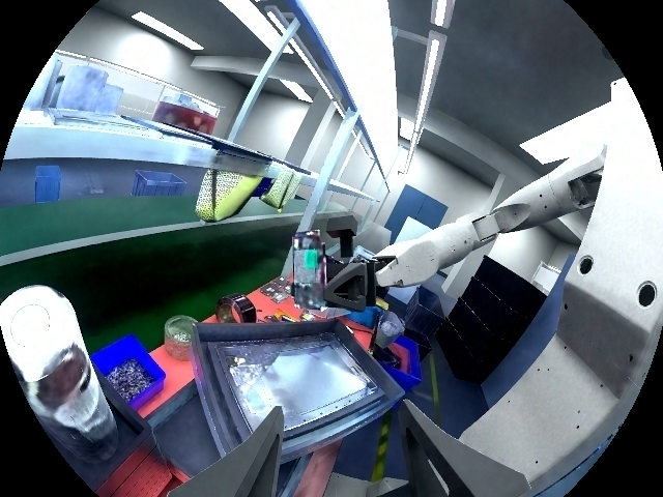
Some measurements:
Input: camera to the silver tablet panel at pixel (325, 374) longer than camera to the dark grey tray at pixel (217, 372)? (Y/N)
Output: Y
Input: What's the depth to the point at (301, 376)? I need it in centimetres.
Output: 32.8
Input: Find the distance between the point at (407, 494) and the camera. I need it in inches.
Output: 11.9
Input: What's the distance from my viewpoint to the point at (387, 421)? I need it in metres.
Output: 1.260
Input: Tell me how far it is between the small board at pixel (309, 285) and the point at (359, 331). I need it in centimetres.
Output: 65.9
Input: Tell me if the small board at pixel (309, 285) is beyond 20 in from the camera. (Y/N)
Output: N
